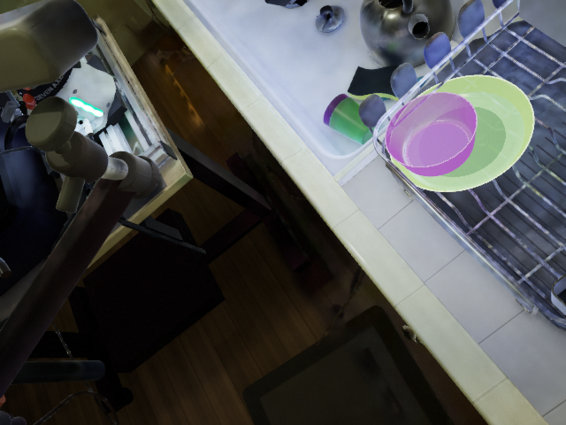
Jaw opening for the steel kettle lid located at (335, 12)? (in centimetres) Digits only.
7.2

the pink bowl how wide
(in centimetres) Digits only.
12.0

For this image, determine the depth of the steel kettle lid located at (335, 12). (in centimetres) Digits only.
107.8

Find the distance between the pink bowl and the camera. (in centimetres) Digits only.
63.9

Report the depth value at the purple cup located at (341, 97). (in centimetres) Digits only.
93.6

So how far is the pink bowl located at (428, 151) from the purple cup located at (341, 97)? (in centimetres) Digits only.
34.5

